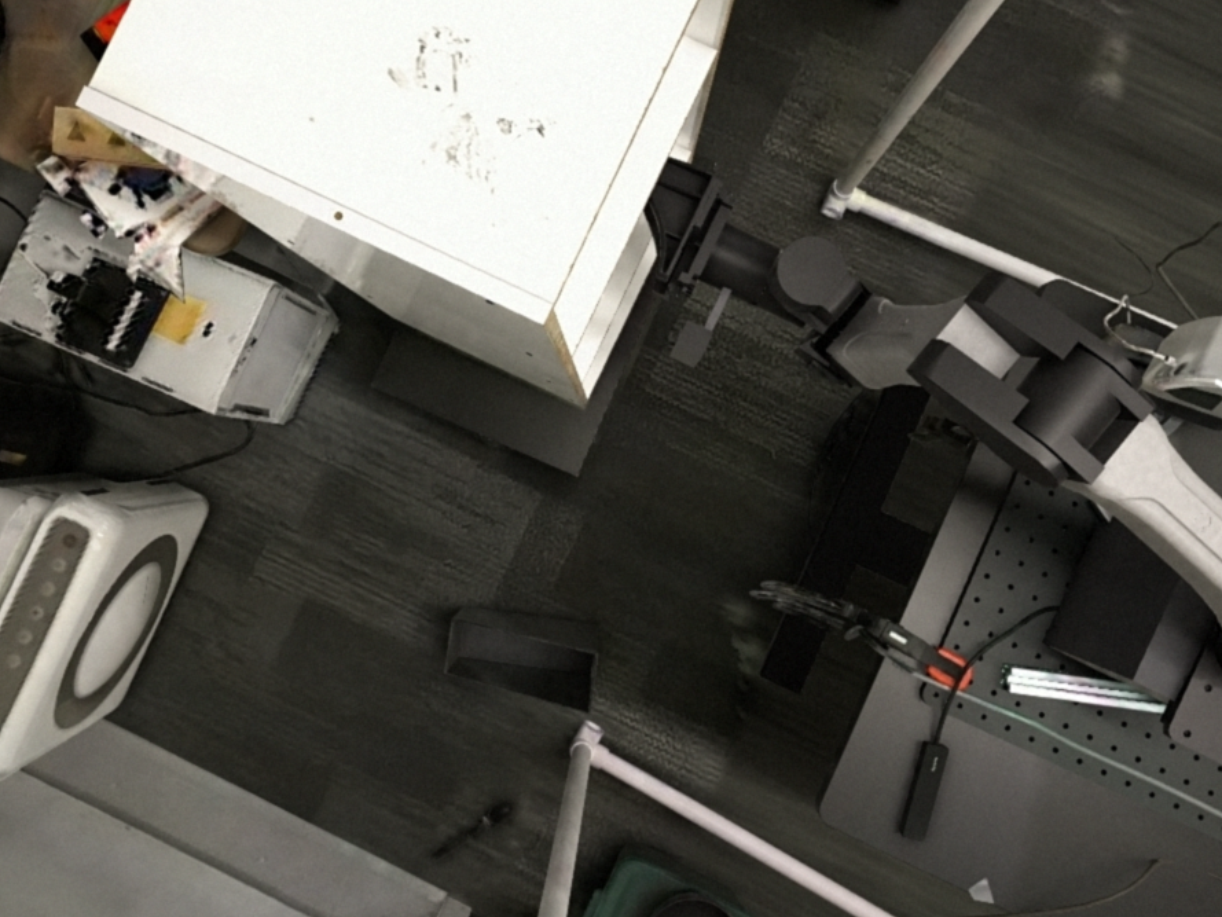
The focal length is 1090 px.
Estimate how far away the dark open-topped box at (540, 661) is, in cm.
199.2
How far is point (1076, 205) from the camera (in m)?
2.010
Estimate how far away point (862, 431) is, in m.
1.991
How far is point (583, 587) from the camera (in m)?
1.980
